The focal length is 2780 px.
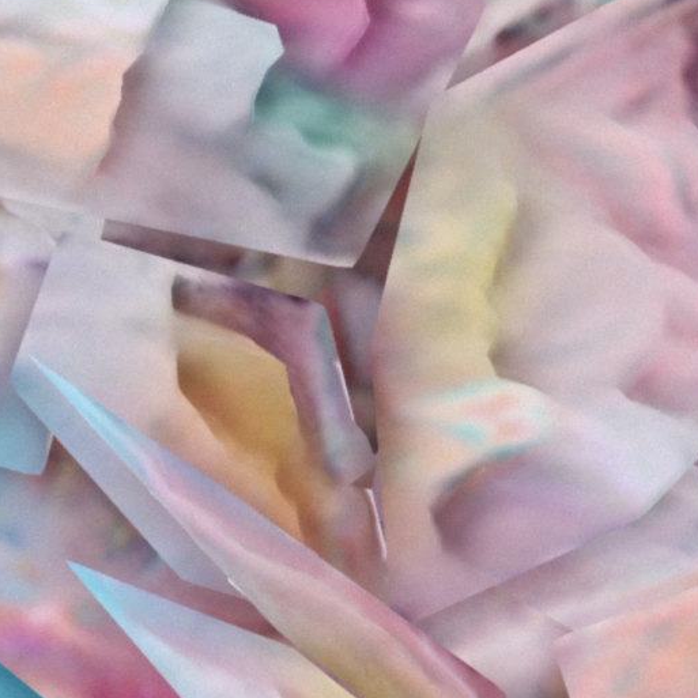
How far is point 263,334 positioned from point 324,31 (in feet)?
0.122

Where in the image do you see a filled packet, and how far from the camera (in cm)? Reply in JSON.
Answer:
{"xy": [657, 309], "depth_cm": 31.3}

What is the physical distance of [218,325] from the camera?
32.5cm

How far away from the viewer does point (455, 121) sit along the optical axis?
32.9 cm

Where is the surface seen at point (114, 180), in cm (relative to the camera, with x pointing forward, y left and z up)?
(32.7, 2.8, 2.0)

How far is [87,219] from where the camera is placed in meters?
0.341

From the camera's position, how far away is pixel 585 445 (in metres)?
0.310

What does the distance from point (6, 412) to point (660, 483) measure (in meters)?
0.078

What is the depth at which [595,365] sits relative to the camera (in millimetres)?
314

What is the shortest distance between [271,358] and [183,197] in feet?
0.075

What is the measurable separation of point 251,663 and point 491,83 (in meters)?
0.085

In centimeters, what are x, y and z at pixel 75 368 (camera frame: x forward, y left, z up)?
(31.8, 3.1, -0.2)

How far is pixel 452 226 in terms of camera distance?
1.057 feet

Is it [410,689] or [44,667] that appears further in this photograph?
[44,667]

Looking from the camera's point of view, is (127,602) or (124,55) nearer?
(127,602)

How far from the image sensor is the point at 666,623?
30.2cm

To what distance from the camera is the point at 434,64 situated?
0.335m
